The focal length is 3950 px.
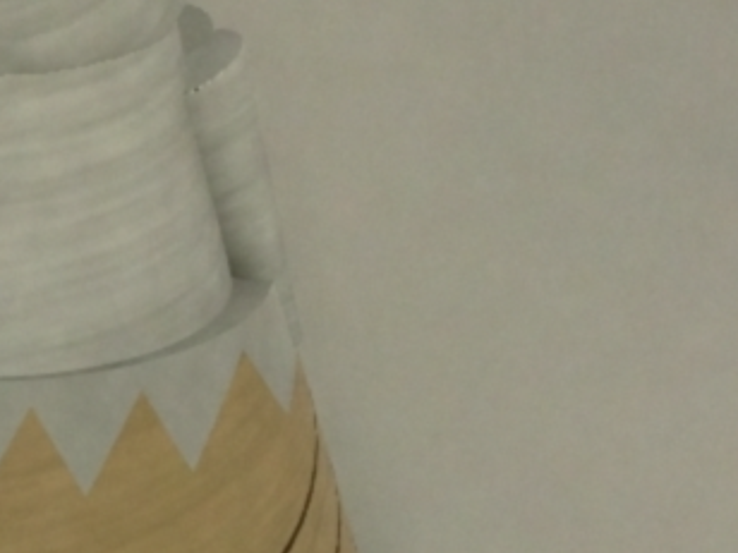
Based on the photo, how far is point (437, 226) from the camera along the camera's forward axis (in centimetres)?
61.7

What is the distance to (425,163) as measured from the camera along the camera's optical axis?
24.69 inches

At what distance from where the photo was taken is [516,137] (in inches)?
24.94

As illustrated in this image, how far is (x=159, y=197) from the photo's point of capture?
497 millimetres

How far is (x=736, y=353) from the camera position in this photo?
603 millimetres

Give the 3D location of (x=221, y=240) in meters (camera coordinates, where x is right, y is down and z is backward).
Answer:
(-0.019, -0.005, -0.517)

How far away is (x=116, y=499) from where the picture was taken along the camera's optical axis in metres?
0.49

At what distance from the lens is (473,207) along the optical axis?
62.1 cm

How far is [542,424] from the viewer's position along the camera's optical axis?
0.59 m

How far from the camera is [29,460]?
19.24 inches

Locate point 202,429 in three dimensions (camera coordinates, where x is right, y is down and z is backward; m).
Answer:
(-0.021, 0.019, -0.502)

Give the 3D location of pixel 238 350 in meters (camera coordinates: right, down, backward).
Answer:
(-0.017, 0.010, -0.507)
